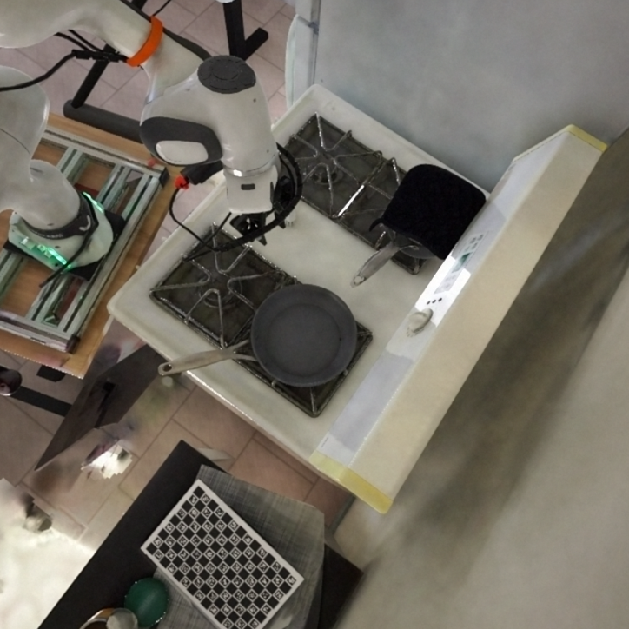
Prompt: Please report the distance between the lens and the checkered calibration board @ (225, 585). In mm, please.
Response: 925

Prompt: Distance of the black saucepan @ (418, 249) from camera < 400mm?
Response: no

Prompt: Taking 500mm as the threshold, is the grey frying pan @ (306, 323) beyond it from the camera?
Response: yes

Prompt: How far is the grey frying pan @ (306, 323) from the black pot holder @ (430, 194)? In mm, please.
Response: 358

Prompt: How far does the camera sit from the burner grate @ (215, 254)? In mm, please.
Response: 964

